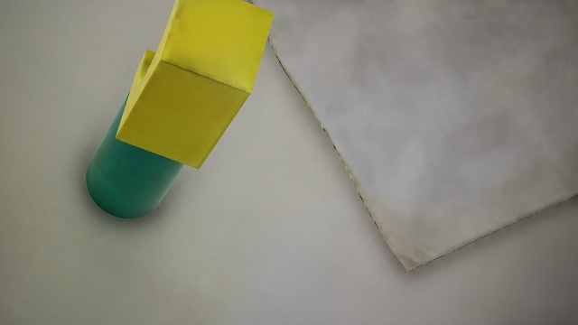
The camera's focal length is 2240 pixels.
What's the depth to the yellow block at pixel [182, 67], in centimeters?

66.9

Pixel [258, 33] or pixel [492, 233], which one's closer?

pixel [258, 33]

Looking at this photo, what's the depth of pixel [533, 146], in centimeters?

83.6

